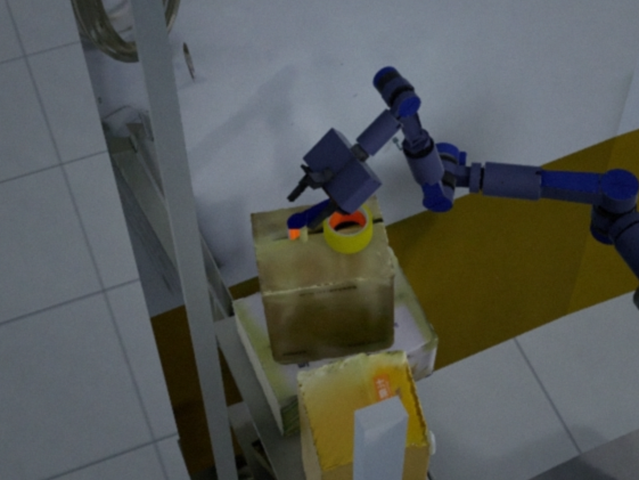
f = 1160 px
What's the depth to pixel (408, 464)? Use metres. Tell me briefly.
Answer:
Maybe 2.15 m.
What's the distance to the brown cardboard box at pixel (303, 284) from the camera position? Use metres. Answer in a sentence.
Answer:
It's 2.23 m away.
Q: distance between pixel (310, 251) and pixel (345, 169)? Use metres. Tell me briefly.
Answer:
About 0.19 m apart.
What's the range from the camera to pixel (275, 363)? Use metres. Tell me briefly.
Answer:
2.45 m, roughly.
